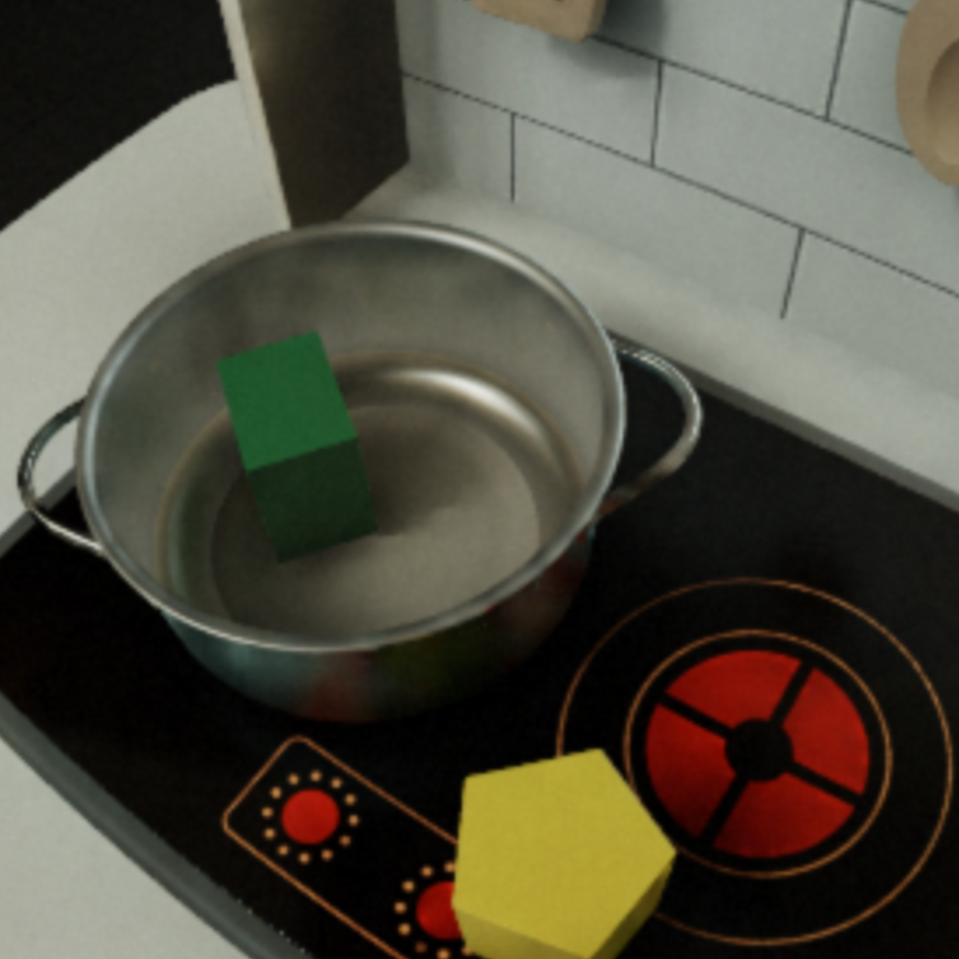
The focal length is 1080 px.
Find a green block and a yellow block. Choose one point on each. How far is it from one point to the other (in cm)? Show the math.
Green block: at (278, 453), depth ~ 23.4 cm
Yellow block: at (568, 841), depth ~ 17.7 cm
Difference across the image ~ 9.1 cm
Depth difference = 23.4 - 17.7 = 5.7 cm
Distance = sqrt(difference across the image**2 + depth difference**2) = sqrt(9.1**2 + 5.7**2) = 10.7 cm
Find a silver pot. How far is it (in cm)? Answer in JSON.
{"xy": [512, 379], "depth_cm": 29.0}
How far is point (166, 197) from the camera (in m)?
0.365
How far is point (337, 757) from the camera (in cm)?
22.8
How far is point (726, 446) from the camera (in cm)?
28.9
